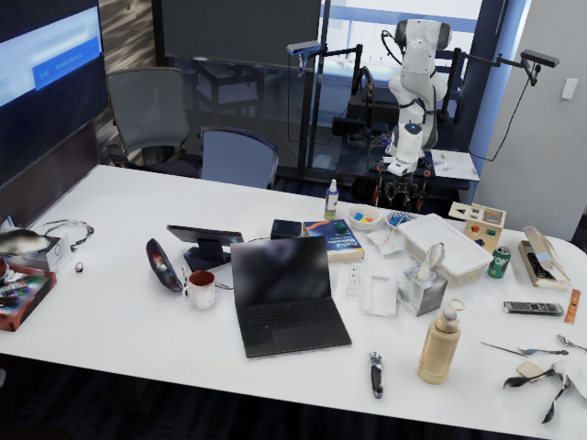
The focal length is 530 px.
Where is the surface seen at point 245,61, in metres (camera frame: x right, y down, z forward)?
(-0.337, -1.108, 3.716)

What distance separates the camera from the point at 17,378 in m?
2.224

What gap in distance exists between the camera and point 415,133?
2.019m

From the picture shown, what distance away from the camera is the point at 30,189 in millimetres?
2122

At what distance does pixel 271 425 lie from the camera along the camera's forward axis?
7.564 feet

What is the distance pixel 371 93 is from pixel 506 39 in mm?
1218

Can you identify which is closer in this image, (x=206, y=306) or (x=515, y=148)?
(x=206, y=306)

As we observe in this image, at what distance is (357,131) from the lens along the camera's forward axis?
107.97 inches

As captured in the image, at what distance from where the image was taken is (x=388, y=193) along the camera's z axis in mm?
2188

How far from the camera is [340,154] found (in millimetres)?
2588

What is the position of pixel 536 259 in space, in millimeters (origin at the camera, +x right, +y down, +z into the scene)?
(980, 161, 2145)

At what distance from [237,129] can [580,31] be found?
6.296 feet

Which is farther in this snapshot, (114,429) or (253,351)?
(114,429)

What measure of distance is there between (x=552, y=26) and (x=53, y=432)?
300.3 cm

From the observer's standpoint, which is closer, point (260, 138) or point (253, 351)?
point (253, 351)

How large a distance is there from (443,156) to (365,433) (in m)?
1.337

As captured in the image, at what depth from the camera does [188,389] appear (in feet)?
8.012
